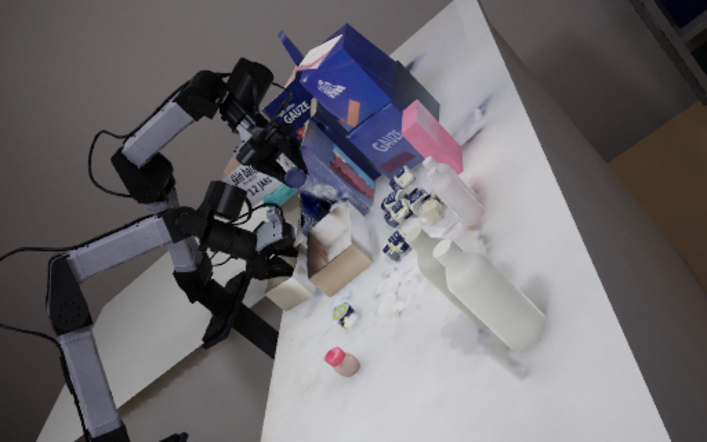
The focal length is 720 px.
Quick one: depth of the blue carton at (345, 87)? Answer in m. 1.39 m.
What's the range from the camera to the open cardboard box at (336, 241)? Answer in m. 1.52 m.
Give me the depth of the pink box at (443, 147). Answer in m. 1.31 m.
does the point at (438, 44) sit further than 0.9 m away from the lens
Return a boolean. True
